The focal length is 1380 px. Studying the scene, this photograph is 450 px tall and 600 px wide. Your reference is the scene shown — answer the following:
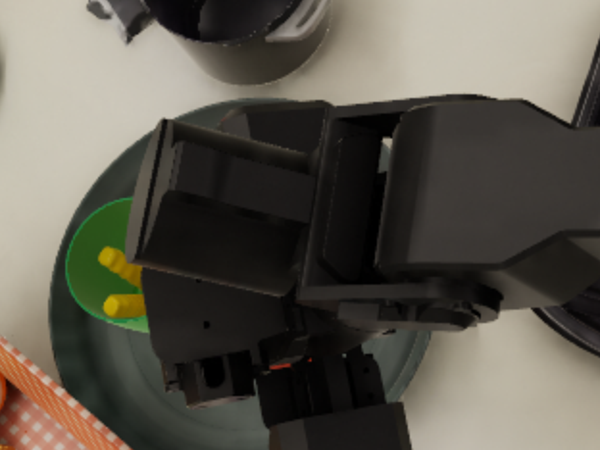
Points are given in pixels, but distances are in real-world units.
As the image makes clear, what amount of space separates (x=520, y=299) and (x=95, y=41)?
57.6cm

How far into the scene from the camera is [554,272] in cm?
45.9

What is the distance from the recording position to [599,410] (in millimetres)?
818

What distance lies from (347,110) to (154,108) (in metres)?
0.46

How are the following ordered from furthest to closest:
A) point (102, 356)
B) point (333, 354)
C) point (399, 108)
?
point (102, 356) → point (333, 354) → point (399, 108)

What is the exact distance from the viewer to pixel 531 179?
17.81 inches

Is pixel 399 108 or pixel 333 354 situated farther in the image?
pixel 333 354

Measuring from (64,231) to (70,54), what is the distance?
132mm

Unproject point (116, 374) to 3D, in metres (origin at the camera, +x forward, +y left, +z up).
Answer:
(0.897, 0.116, -0.095)

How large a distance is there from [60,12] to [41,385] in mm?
309

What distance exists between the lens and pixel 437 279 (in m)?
0.47

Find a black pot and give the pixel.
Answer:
(250, 25)

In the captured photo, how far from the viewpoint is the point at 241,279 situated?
52.7 cm

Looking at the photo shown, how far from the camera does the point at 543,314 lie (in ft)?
2.68

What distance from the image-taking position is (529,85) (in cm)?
89.6

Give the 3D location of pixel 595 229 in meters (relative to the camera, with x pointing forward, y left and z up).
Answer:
(0.436, -0.094, -0.002)

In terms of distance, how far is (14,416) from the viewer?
905 millimetres
